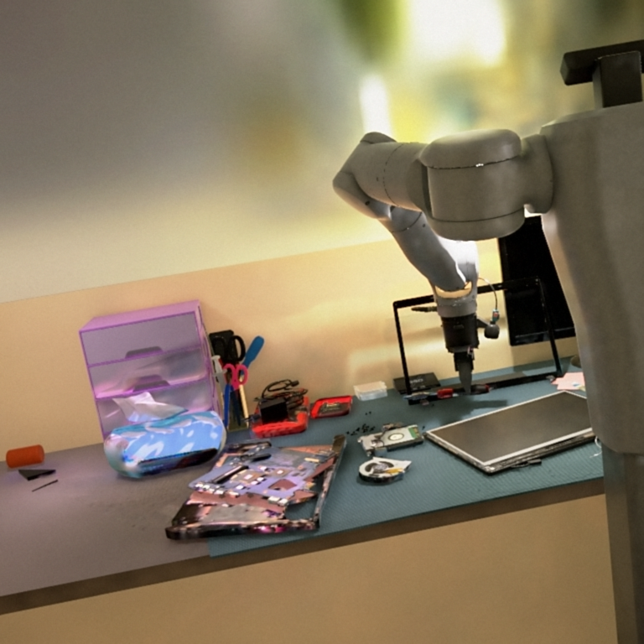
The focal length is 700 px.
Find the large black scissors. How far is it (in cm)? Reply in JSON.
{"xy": [228, 349], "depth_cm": 153.5}
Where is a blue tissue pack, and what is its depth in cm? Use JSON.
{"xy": [154, 444], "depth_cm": 128.7}
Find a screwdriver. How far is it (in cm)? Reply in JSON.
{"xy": [482, 390], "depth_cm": 138.5}
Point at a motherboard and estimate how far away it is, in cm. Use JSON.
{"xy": [246, 474], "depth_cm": 118.2}
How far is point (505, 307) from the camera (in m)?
1.524
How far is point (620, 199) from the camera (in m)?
0.788
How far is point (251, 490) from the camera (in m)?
1.119
